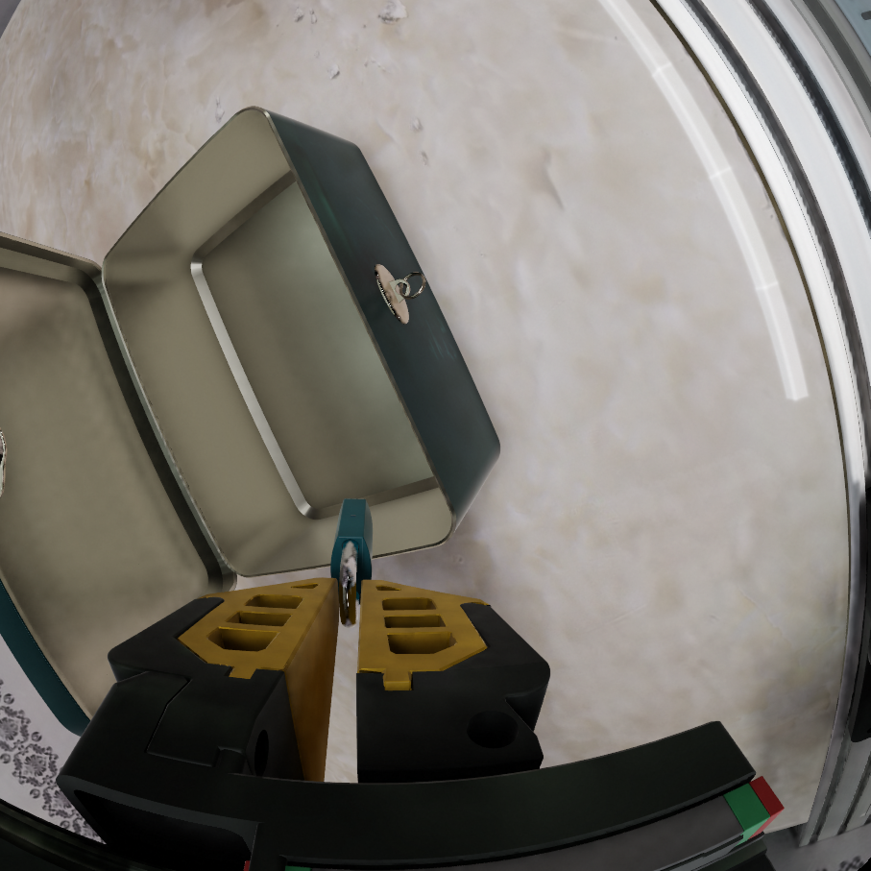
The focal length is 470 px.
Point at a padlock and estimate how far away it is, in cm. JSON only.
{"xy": [350, 535], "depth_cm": 12.0}
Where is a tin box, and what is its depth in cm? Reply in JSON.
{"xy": [324, 327], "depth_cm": 23.0}
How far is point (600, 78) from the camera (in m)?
0.149
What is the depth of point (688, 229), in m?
0.150
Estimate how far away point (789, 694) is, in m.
0.153
